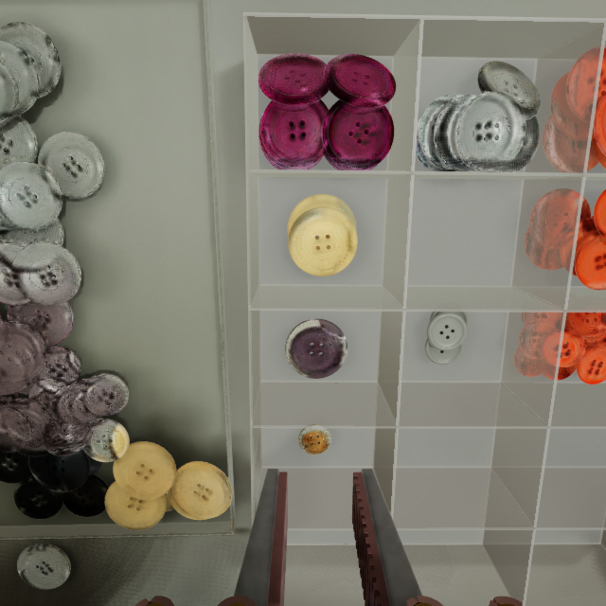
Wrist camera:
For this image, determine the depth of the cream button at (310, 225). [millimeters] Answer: Looks like 201 mm.
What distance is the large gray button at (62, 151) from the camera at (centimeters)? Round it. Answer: 20 cm.
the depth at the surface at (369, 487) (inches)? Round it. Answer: Maybe 6 in.
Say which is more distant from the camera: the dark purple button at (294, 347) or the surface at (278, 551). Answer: It would be the dark purple button at (294, 347).
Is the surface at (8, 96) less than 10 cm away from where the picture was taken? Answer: no
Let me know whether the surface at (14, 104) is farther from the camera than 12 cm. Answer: yes
